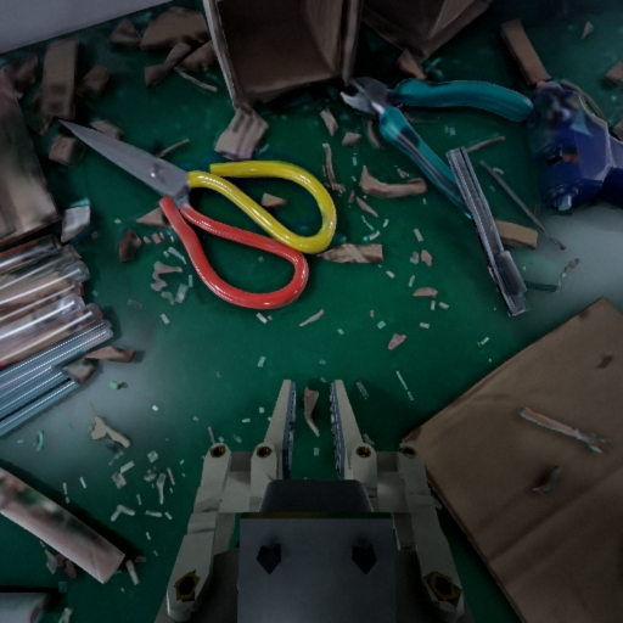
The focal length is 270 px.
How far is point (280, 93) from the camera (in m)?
0.238
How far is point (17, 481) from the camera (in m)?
0.171
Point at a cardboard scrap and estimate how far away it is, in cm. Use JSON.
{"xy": [309, 405], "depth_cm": 18.4}
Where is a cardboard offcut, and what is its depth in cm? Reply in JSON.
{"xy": [190, 63], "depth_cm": 24.7}
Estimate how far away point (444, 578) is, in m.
0.071
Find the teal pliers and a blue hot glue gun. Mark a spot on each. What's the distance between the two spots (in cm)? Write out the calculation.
Teal pliers: at (478, 93), depth ~ 22.8 cm
Blue hot glue gun: at (551, 136), depth ~ 21.0 cm
Difference across the image ~ 6.6 cm
Depth difference = 22.8 - 21.0 = 1.8 cm
Distance = sqrt(difference across the image**2 + depth difference**2) = sqrt(6.6**2 + 1.8**2) = 6.8 cm
